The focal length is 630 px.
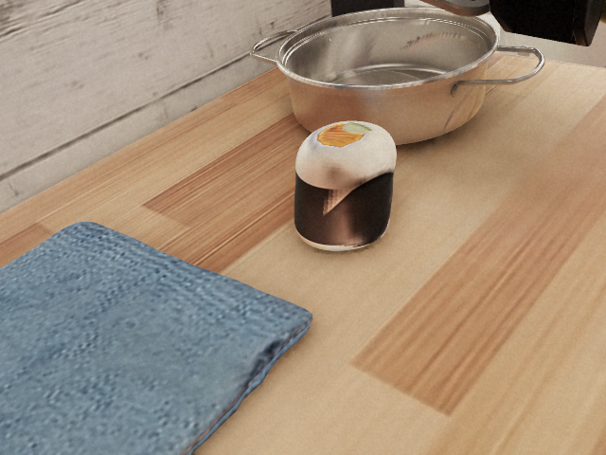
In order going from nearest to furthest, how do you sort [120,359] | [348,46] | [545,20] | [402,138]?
1. [545,20]
2. [120,359]
3. [402,138]
4. [348,46]

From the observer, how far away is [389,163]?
0.19 metres

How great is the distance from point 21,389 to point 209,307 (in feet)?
0.18

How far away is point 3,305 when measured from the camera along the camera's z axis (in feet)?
0.66

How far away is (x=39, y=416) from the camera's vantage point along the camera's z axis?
0.529ft

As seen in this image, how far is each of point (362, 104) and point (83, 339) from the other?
0.444 feet

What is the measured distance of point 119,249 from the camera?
21.4cm

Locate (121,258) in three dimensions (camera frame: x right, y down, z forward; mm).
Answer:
(-60, 10, 210)

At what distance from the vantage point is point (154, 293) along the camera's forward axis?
194 millimetres

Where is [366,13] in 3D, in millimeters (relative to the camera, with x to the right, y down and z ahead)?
(32, -106, 315)

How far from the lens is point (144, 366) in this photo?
171 millimetres

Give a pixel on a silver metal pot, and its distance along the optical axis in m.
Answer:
[414, 83], 0.237 m

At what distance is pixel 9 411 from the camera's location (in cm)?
16.4

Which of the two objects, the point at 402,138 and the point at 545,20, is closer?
the point at 545,20

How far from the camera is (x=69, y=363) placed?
0.575 ft

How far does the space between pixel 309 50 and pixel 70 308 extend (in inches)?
6.84

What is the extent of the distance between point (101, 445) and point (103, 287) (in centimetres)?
6.1

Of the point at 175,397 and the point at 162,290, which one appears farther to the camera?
the point at 162,290
